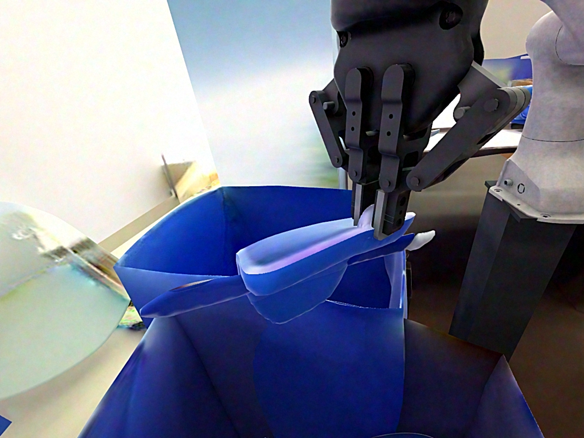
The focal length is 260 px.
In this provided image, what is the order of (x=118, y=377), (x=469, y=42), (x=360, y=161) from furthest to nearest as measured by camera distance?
1. (x=118, y=377)
2. (x=360, y=161)
3. (x=469, y=42)

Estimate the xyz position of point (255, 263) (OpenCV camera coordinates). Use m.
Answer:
(-0.024, 0.029, 0.171)

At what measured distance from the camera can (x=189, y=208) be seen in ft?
2.814

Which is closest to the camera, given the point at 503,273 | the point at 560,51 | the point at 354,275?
the point at 560,51

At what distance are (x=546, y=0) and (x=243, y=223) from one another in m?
0.926

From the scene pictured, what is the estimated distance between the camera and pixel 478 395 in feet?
1.572

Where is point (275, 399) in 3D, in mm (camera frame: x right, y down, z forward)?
(-46, 502, 723)

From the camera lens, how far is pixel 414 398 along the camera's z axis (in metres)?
0.552

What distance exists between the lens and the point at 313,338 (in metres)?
0.513

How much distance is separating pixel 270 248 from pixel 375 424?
0.579 meters

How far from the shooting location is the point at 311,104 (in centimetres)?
19.5

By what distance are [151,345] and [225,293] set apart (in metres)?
0.379

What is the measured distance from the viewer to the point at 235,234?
0.995 metres

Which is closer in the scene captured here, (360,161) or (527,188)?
(360,161)

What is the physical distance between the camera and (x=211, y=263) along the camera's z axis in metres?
0.959

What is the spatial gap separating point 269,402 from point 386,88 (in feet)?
2.816

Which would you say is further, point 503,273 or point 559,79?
point 503,273

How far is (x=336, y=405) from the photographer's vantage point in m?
0.585

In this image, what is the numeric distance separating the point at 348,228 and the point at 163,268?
73.4 cm

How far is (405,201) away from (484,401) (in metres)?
0.525

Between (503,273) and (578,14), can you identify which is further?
(503,273)

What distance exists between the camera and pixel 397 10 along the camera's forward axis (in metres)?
0.111

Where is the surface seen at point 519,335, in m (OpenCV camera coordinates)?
(0.714, 0.364, 0.815)
